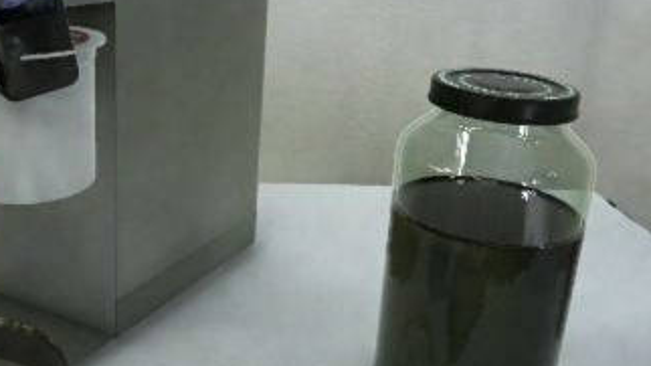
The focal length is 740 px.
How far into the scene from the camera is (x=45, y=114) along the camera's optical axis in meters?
0.212

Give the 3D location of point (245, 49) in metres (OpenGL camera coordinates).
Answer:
(-0.053, 0.089, -0.490)

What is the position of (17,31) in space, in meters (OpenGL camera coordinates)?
(-0.082, 0.040, -0.196)

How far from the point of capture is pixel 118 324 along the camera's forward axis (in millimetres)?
430

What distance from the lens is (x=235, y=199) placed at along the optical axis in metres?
0.523

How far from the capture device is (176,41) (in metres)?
0.419

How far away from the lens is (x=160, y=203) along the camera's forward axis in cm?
44.1

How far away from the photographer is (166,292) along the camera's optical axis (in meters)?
0.469

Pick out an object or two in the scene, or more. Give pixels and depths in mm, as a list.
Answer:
- dark jar (463,334): 325 mm
- coffee pod (23,142): 212 mm

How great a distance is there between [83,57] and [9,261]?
0.281 metres

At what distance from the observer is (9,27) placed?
7.66 inches

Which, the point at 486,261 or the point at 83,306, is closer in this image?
the point at 486,261

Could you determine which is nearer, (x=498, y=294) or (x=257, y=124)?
(x=498, y=294)

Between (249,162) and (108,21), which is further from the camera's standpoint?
(249,162)

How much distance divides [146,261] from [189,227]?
1.69 inches

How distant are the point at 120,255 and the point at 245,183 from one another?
13.4 cm

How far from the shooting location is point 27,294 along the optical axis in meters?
0.456

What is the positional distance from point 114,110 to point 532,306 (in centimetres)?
22.8
